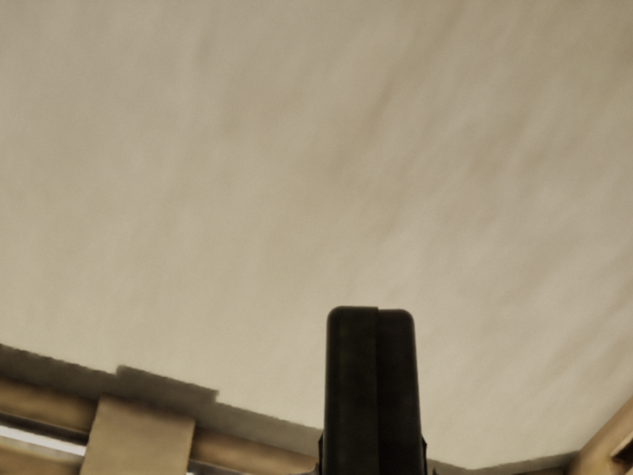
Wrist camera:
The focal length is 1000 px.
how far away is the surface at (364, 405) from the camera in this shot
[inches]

Roughly 4.7 in.

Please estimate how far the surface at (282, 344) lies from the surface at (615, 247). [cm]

Close to 9.8 cm.

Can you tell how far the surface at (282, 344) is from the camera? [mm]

Depth: 292 mm.

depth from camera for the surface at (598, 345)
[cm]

About 28.4 cm from the camera.

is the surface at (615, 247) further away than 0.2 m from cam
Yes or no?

Yes

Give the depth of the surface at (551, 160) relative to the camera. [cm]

24.0 cm.

